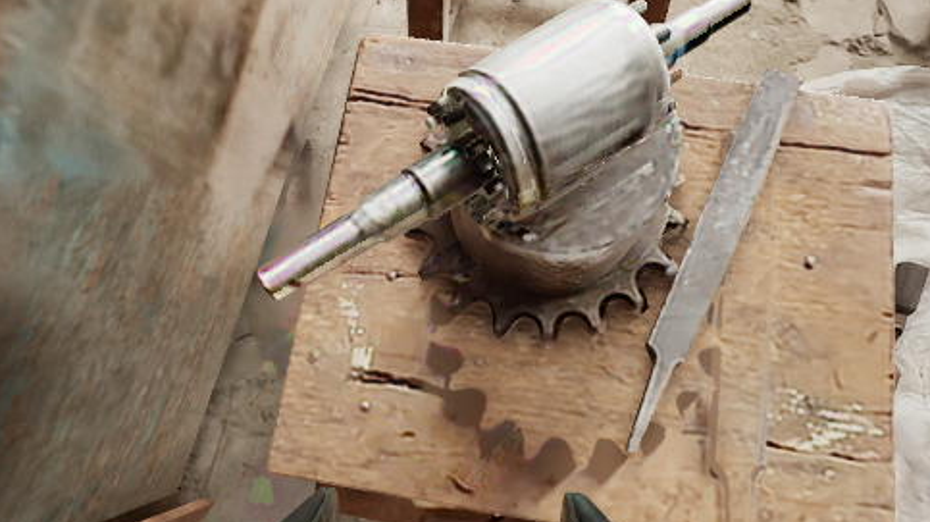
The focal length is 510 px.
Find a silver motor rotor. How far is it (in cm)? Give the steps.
Location: (561, 106)
Edges: (464, 69), (546, 205)
Span in pixels = sqrt((546 - 464)^2 + (205 - 69)^2) = 159 px
Real span: about 5.1 cm
Depth = focal length * real span / span in pixels = 510 * 5.1 / 159 = 16.4 cm
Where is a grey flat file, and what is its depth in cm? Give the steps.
Location: (751, 160)
Edges: (625, 443), (787, 75)
Span in pixels = sqrt((787 - 625)^2 + (443 - 75)^2) = 402 px
Real span: about 22.4 cm
Depth = focal length * real span / span in pixels = 510 * 22.4 / 402 = 28.4 cm
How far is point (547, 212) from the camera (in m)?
0.202
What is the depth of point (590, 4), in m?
0.165
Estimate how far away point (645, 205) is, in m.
0.201
